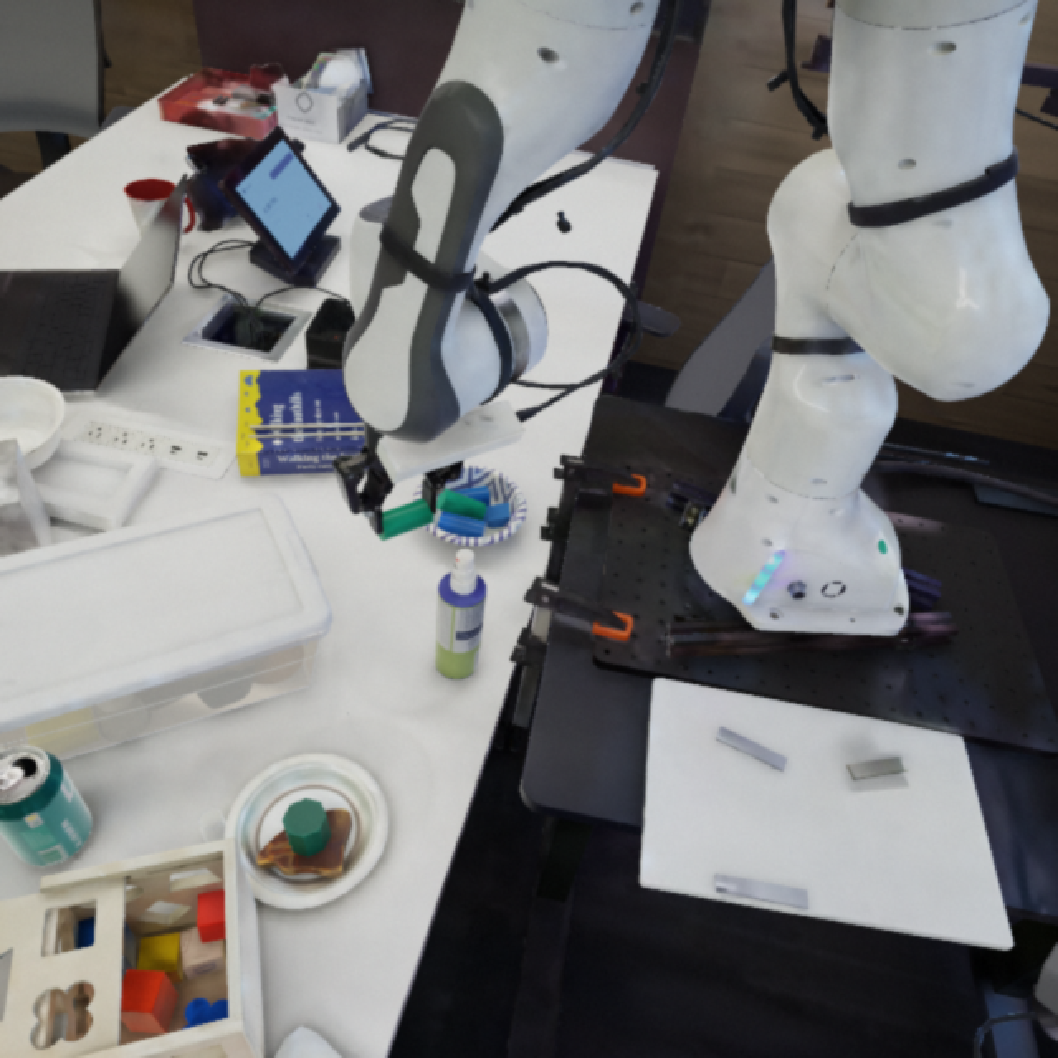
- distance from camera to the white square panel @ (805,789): 0.735 m
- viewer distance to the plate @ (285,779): 0.841 m
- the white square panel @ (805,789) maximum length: 0.300 m
